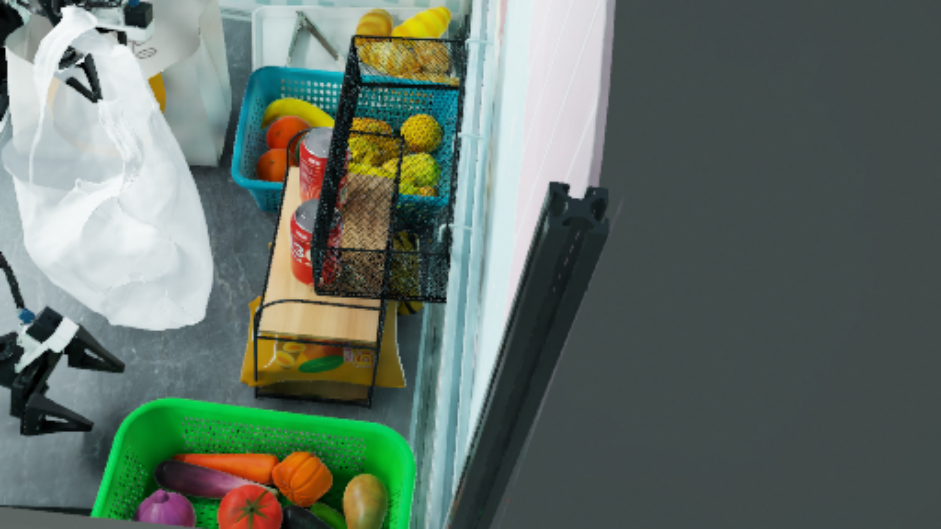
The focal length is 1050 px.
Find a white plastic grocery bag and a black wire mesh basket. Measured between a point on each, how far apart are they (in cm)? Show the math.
White plastic grocery bag: pixel (96, 210), depth ≈ 129.3 cm
Black wire mesh basket: pixel (348, 101), depth ≈ 131.4 cm
Offset in the image plane ≈ 33.8 cm
Depth offset = 131.4 - 129.3 = 2.1 cm
Total distance = sqrt(offset in the image plane^2 + depth offset^2) = sqrt(33.8^2 + 2.1^2) = 33.9 cm
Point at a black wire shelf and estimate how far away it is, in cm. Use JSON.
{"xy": [344, 322], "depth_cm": 135.3}
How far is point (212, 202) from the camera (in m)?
1.654
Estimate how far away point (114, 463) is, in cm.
127.0
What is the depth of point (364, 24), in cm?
188.2
